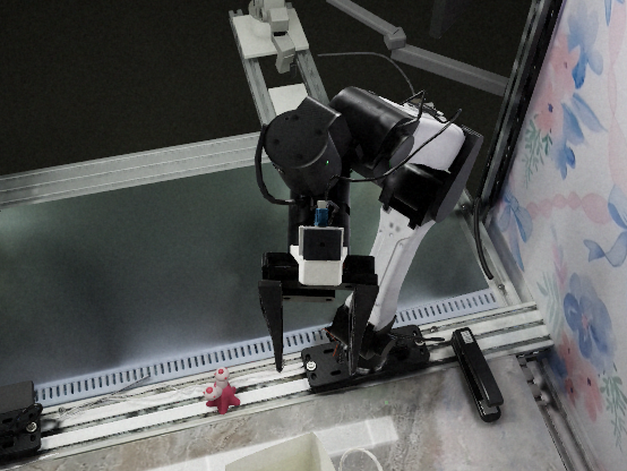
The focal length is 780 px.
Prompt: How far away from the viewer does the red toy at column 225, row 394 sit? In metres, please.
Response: 1.19

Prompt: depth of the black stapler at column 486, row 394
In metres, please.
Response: 1.18

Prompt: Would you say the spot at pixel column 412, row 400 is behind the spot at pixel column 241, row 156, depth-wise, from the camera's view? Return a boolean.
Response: false

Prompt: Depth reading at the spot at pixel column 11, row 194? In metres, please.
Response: 1.47

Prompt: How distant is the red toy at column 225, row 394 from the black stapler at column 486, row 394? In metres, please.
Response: 0.40

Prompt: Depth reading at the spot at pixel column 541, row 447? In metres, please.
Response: 1.18

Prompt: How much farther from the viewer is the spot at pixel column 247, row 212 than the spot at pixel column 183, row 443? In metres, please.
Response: 0.28

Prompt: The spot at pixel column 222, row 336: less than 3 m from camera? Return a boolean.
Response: true

